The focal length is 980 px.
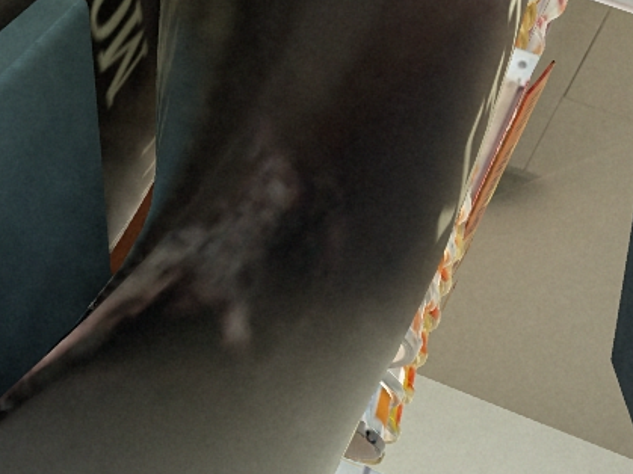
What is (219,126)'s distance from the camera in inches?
1.39

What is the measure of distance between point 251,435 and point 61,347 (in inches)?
0.66

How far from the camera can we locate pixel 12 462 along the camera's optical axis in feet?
0.098

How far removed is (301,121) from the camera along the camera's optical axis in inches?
1.41

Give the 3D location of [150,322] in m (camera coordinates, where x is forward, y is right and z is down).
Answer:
(0.031, -0.005, 0.003)

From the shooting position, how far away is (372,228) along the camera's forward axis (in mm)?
41

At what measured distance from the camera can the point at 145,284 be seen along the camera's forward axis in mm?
31

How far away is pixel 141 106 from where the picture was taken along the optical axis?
0.372ft

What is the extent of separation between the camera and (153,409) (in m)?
0.035

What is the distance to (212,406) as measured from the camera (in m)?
0.038

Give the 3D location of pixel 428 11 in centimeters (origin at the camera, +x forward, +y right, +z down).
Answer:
(4.1, 0.5, -1.0)

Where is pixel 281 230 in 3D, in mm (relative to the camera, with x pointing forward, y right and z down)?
(36, -1, 0)

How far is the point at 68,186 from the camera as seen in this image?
2.57 inches
